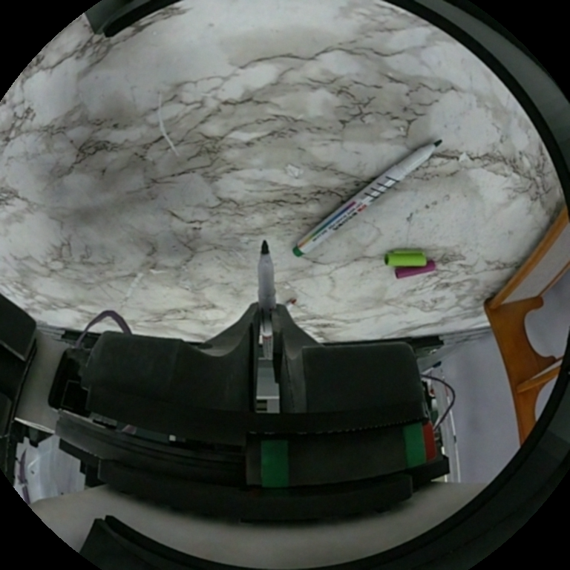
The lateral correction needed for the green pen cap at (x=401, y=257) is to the right.
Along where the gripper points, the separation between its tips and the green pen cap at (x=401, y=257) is 0.053 m.
